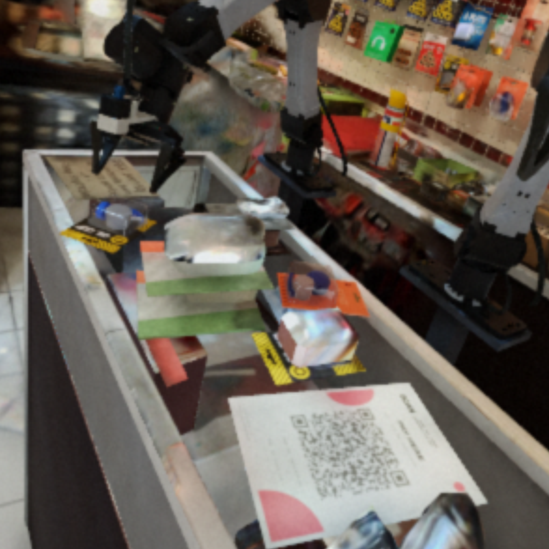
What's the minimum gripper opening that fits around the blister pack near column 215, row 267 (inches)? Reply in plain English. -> 6.0 inches, roughly.
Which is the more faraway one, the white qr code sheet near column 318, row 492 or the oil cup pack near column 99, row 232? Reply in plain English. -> The oil cup pack is the farther one.
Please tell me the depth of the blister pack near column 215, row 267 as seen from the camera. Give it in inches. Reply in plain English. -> Its depth is about 23.2 inches.
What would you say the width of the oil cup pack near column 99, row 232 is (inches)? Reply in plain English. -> It measures about 4.1 inches.
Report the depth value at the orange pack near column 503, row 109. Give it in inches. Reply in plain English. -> Roughly 58.9 inches.
